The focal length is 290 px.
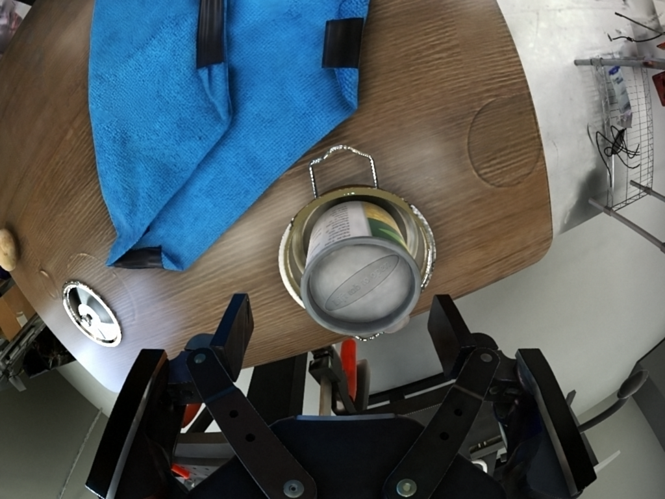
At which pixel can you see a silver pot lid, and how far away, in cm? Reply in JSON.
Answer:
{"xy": [85, 307], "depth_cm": 24.2}

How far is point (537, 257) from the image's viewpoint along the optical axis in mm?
210

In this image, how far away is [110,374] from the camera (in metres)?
0.31

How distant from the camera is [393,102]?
160mm

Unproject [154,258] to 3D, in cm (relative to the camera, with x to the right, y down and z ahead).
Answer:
(-14.3, 0.7, 20.2)

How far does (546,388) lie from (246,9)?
0.766ft

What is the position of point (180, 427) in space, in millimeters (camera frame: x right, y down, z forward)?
(-60, 69, 87)

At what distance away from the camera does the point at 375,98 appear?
159 mm

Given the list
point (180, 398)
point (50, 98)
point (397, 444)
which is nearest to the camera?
point (397, 444)

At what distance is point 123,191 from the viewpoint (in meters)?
0.17

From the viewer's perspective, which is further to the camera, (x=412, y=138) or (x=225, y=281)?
(x=225, y=281)

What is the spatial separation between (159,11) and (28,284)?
38.7cm

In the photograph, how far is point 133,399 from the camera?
0.07 metres

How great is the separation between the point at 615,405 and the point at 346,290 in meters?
0.44

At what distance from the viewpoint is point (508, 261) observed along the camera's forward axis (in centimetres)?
21.2

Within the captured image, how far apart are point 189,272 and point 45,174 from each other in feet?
0.62

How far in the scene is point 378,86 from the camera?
15.5cm
